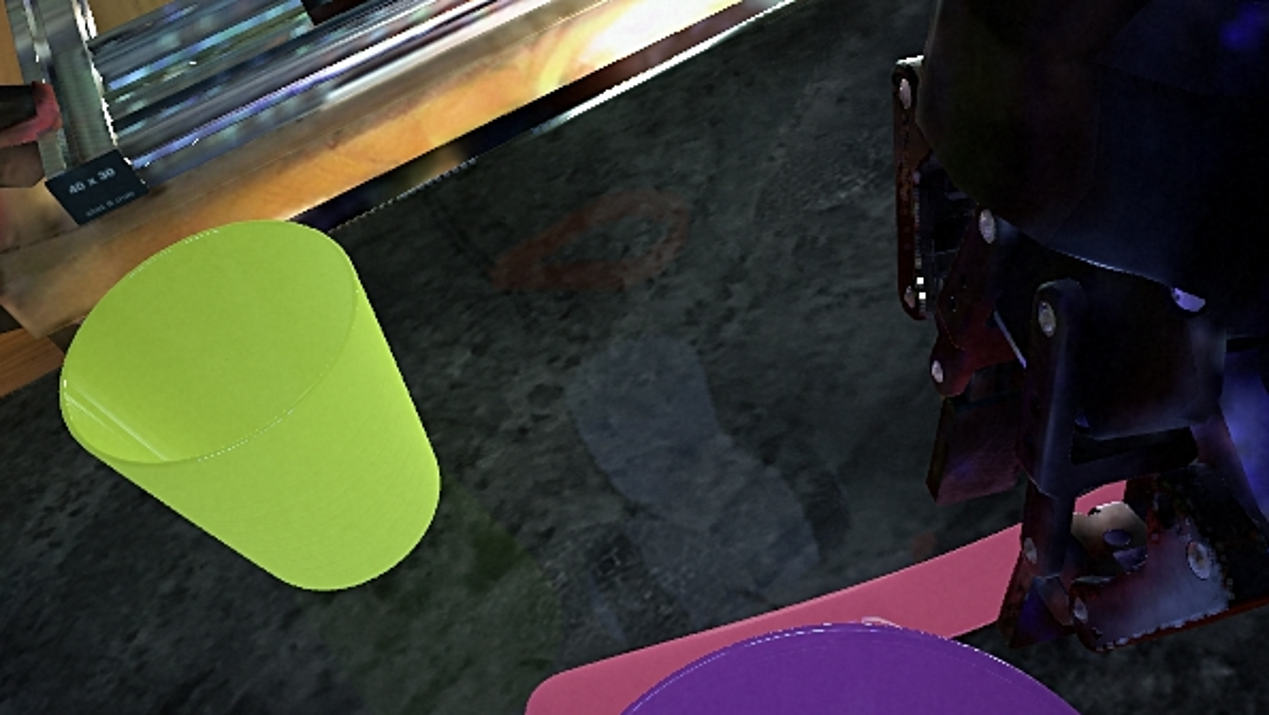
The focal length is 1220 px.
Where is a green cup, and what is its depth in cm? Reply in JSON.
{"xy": [237, 329], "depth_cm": 33.9}
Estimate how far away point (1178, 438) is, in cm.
22.8
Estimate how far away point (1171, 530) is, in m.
0.190
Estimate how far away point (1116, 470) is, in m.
0.228
